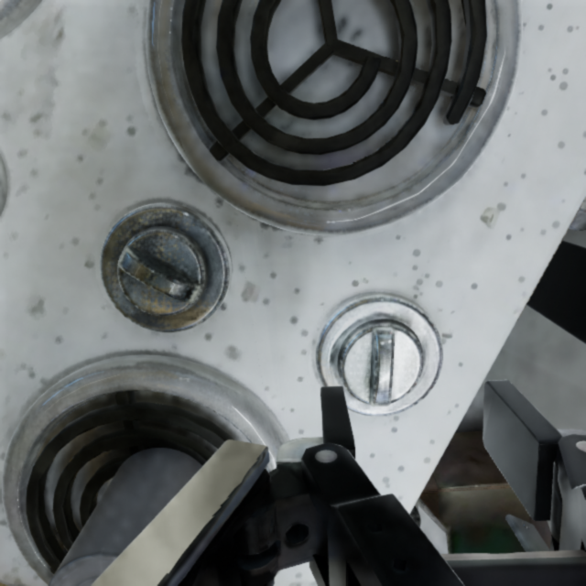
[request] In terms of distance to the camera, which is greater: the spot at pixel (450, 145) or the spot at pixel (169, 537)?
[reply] spot at pixel (450, 145)
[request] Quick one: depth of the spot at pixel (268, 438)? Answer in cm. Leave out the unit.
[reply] 23
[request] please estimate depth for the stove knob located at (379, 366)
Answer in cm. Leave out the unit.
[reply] 21
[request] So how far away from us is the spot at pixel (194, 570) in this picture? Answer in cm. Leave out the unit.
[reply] 9
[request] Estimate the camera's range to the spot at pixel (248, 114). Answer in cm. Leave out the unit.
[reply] 19
